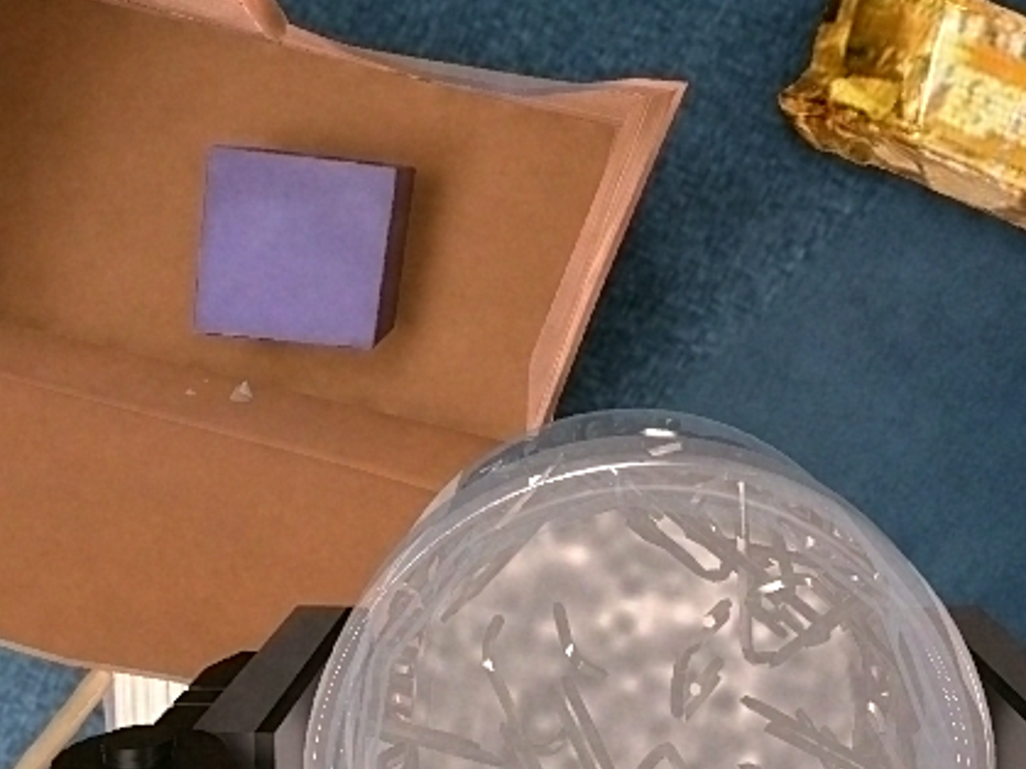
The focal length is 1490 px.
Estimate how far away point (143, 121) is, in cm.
45.8
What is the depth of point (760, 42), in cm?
45.7
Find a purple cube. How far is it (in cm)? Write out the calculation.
Position in the image: (275, 263)
Edge pixels: (294, 342), (312, 154)
Size in the image = √((312 - 294)² + (342 - 154)²) = 189 px
Physical size ≈ 5.1 cm
Distance from the camera = focal length × physical size / size in the image = 1490 × 5.1 / 189 = 40.2 cm
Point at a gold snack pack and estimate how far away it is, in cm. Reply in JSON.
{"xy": [1005, 113], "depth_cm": 41.8}
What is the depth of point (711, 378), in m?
0.471
